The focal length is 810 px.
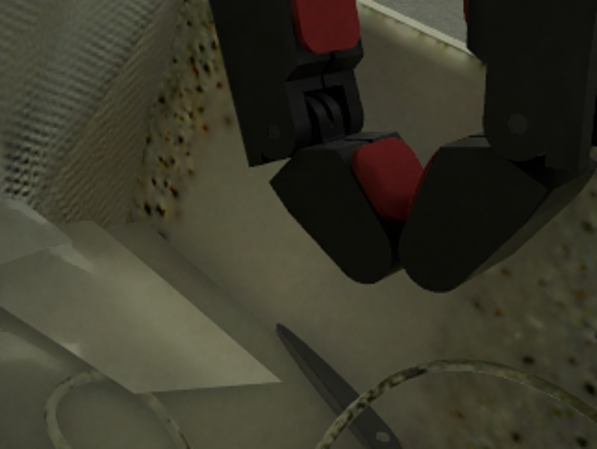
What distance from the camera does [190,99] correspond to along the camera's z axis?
399mm

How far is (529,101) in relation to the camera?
0.227m

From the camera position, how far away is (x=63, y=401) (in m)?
0.293

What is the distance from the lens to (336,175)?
0.914ft

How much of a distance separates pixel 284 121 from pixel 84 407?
127mm

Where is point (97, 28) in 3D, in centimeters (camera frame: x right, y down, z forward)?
(-9.2, -8.9, 35.9)

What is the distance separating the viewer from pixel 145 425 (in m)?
0.297

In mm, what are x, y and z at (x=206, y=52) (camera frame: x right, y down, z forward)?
(-45, -83, 387)

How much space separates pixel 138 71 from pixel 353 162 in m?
0.160

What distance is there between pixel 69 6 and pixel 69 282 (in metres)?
0.120

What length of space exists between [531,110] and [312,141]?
0.301 ft

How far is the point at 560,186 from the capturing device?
237 mm

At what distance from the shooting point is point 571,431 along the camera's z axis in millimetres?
299

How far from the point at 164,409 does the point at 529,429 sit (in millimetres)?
136

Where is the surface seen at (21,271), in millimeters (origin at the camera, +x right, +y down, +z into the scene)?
(-120, 20, 343)

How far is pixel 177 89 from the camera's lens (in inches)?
15.91

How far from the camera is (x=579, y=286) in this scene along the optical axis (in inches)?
11.36
